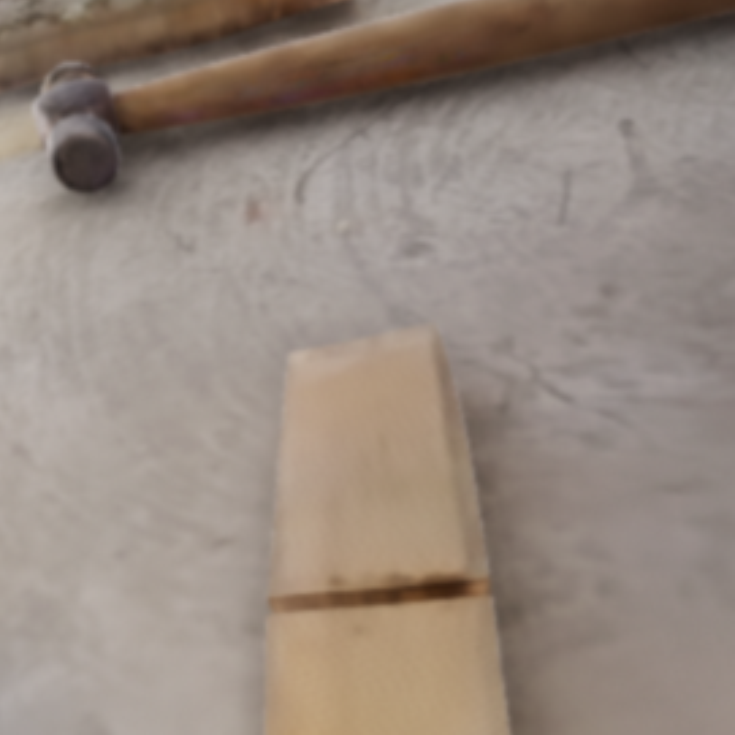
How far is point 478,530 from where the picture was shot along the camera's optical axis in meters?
0.206

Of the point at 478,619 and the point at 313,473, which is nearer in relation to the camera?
the point at 478,619

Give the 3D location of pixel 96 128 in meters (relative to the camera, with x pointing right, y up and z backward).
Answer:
(-0.098, 0.086, -0.385)

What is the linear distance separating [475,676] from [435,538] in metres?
0.036

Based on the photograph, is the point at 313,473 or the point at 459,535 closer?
the point at 459,535

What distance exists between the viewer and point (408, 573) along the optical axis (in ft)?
0.651

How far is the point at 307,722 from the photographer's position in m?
0.171

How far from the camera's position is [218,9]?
50.3cm

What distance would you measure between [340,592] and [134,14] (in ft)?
1.231

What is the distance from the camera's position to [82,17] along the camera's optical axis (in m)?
0.492

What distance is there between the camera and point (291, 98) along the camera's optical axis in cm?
42.3

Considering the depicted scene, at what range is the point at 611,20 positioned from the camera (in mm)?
435

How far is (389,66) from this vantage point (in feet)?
1.389

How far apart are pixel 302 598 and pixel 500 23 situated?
29.2cm

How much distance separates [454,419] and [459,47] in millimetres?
232

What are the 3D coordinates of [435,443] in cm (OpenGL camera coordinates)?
(1.4, -1.6, -22.9)

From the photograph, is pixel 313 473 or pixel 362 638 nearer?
pixel 362 638
